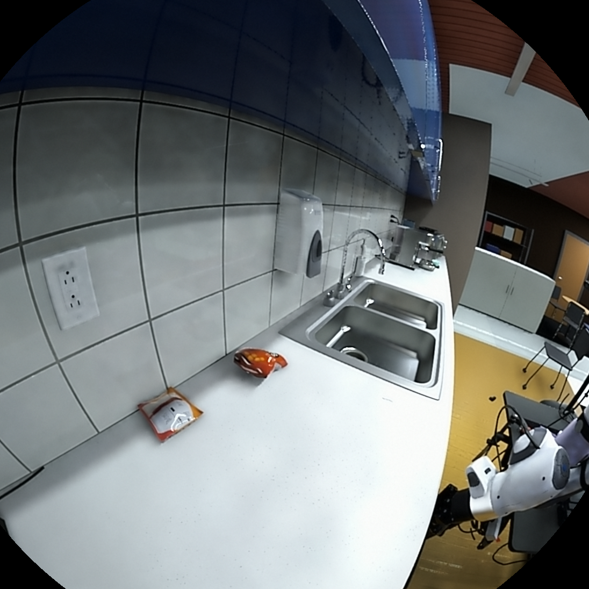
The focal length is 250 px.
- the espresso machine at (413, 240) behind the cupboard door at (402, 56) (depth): 153.5 centimeters
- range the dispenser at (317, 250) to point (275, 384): 39.1 centimeters
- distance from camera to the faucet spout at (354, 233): 94.5 centimeters
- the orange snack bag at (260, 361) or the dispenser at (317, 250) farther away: The dispenser
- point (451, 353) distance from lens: 76.7 centimeters
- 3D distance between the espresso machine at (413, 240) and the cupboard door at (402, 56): 173.4 centimeters
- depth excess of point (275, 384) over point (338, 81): 32.6 centimeters
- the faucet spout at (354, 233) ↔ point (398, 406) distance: 66.1 centimeters
